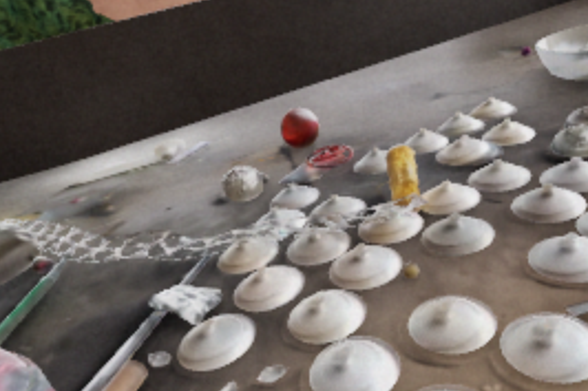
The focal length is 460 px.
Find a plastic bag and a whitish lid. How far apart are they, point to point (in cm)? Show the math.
Plastic bag: pixel (3, 387), depth: about 15.6 cm
Whitish lid: pixel (206, 354), depth: about 15.5 cm
Gap in the image plane: about 7.0 cm
Depth gap = 15.6 - 15.5 = 0.1 cm
Straight-line distance = sqrt(gap in the image plane^2 + depth gap^2) = sqrt(7.0^2 + 0.1^2) = 7.0 cm
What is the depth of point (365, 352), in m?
0.135
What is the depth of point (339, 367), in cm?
13.2
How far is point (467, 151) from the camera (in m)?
0.246
